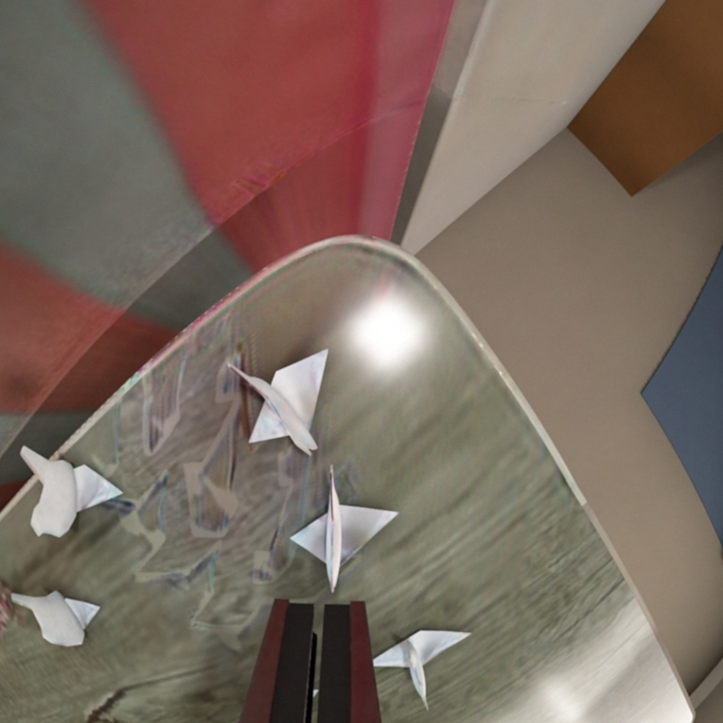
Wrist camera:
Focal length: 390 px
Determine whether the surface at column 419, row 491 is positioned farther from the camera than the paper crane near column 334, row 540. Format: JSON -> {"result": true}
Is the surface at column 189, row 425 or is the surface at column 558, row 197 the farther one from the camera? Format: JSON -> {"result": "surface at column 558, row 197"}
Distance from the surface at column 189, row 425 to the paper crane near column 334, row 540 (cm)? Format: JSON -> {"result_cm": 9.0}
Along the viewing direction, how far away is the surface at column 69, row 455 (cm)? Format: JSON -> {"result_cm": 17.4}
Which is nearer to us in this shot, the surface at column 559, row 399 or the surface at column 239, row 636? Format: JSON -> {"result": "surface at column 239, row 636"}
